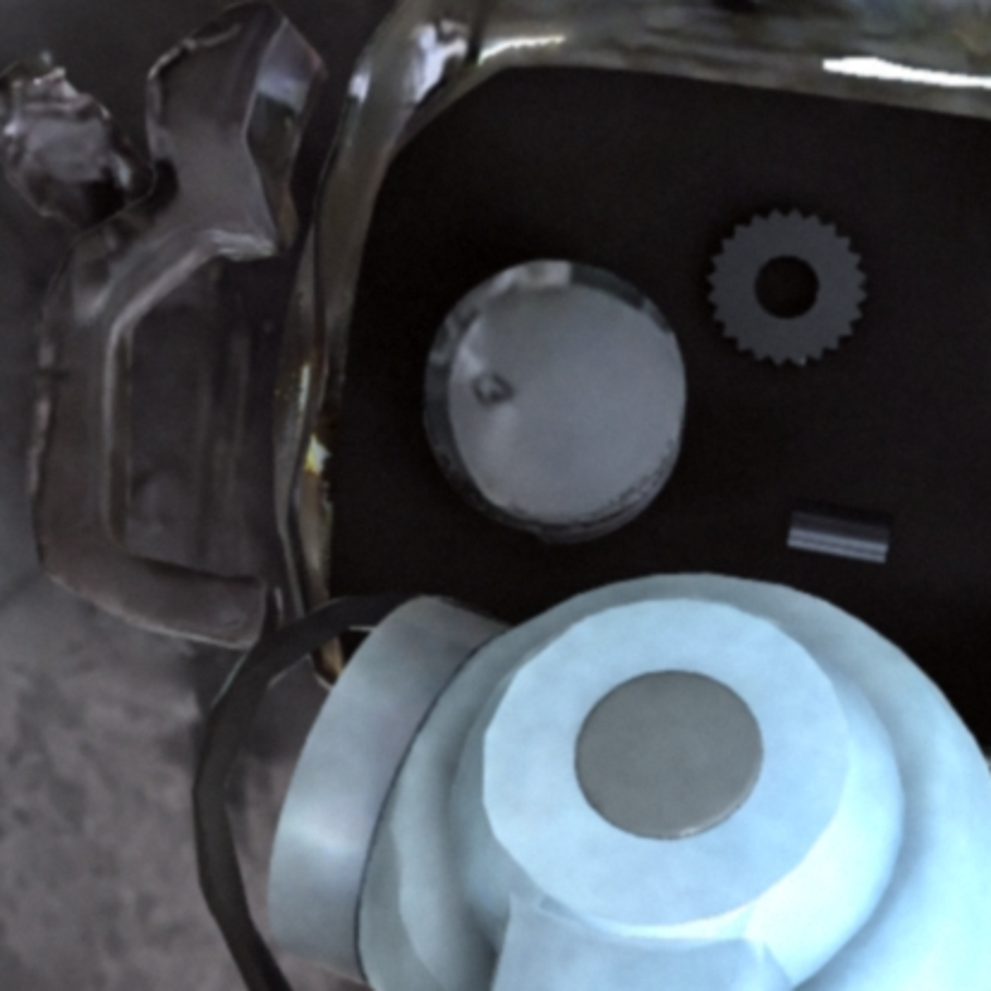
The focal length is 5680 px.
The breadth of the steel sprocket is about 4 centimetres.
The real width of the silver piston located at (x=506, y=365) is roughly 6 centimetres.
The distance between the camera and the steel sprocket comes out to 138 centimetres.
